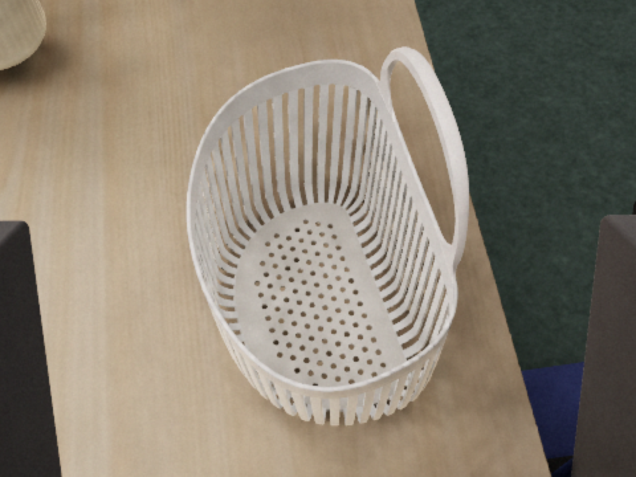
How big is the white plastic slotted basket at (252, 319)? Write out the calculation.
Actual size ≈ 16.1 cm
Edge pixels: (305, 63), (362, 422)
Apparent size = √((362 − 305)² + (422 − 63)²) = 363 px
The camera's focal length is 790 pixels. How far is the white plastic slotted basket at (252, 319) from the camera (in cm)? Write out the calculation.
Depth = focal length × actual size / apparent size = 790 × 16.1 / 363 = 35.0 cm
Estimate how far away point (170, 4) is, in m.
0.484
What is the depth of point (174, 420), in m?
0.358
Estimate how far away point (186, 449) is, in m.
0.352
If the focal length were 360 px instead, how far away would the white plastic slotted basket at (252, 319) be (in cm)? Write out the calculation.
Depth = focal length × actual size / apparent size = 360 × 16.1 / 363 = 16.0 cm
